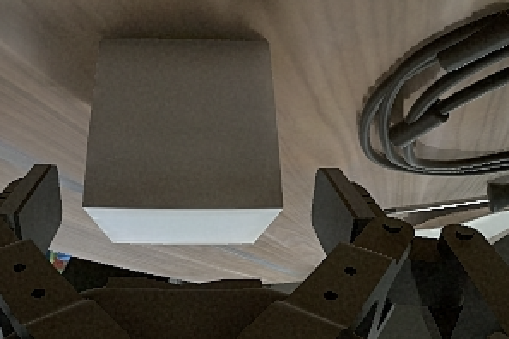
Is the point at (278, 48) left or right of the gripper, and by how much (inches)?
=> 1.4 inches to the right.
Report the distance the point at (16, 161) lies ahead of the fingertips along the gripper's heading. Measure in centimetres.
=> 13.1 centimetres.
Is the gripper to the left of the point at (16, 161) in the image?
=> No.
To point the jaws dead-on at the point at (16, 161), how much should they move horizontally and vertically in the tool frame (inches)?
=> 4.7 inches to the left, 1.8 inches down.
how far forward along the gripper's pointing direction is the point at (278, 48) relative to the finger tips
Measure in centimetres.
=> 3.4 centimetres.
